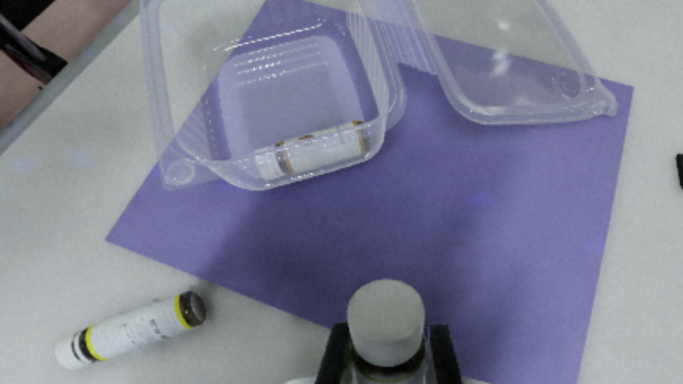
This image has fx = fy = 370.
jaws-to-clear plastic container located at (301, 35) translation	Left: 8 centimetres / up: 14 centimetres / forward: 25 centimetres
